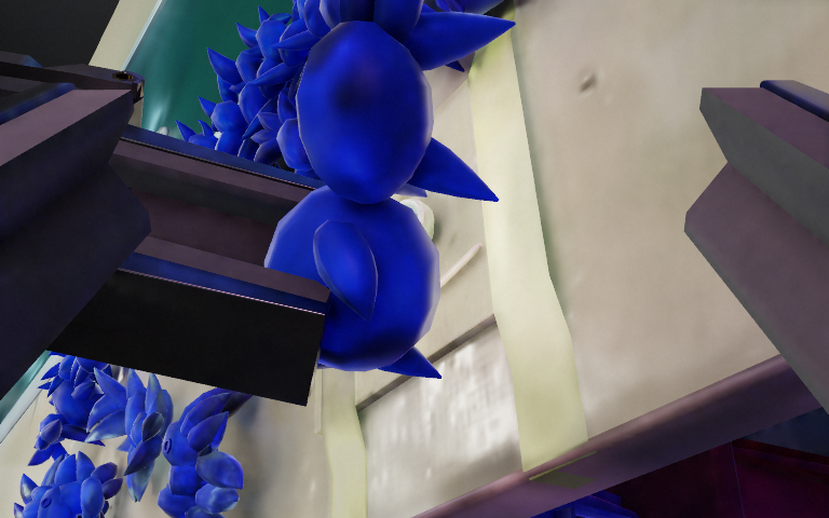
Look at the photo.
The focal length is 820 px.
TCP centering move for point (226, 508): left 9.0 centimeters and down 21.9 centimeters
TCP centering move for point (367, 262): left 0.9 centimeters and down 2.8 centimeters
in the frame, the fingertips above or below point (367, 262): above
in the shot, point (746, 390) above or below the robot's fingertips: below
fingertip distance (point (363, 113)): 2.7 centimeters
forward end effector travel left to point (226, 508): 18.2 centimeters
